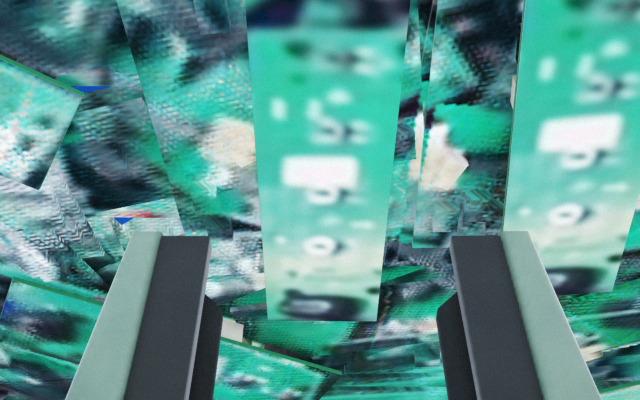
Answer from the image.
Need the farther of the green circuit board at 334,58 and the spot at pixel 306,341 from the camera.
The spot at pixel 306,341.
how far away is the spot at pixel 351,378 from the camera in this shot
20.1 centimetres.
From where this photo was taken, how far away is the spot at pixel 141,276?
10.0 centimetres.
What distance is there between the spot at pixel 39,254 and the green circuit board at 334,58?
8.8 centimetres.
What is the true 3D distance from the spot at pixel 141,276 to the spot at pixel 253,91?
3.8 centimetres.
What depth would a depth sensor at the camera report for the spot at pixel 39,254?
15.9 centimetres.
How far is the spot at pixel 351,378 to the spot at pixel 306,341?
2.6 centimetres.
